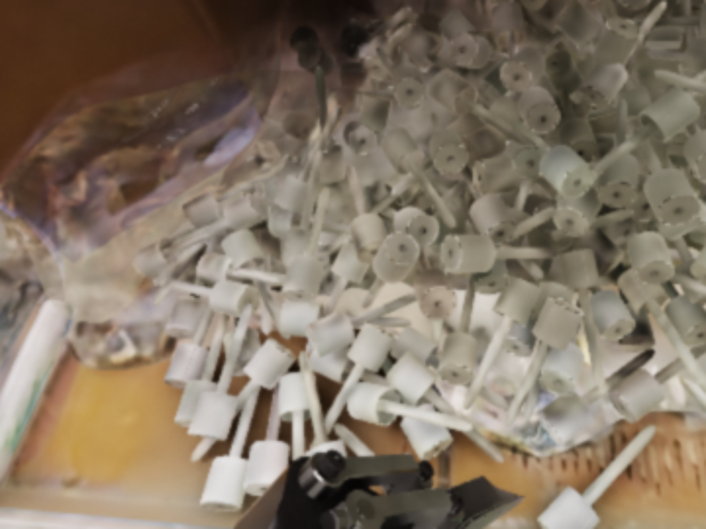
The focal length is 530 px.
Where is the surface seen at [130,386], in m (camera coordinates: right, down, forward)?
(-0.125, 0.071, 0.359)

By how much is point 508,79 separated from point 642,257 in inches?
4.82

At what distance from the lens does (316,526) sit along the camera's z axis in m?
0.131

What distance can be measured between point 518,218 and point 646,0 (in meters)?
0.142

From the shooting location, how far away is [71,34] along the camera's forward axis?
327mm

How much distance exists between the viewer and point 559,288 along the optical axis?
27.2 centimetres

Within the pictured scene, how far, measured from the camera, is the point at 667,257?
239mm

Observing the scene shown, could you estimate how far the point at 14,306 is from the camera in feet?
1.340

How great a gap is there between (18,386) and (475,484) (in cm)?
29.1

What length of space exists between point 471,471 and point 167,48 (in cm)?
31.5

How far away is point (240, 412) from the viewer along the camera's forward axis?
0.330 metres

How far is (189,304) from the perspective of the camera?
1.168ft

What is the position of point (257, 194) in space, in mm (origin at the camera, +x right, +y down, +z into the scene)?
(-54, -47, 359)

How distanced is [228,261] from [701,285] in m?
0.269

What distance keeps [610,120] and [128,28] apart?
305 mm

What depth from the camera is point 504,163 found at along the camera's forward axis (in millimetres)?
270

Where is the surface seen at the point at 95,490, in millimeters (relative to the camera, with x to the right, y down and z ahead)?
(-130, 119, 330)

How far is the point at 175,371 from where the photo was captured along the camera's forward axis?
0.332m
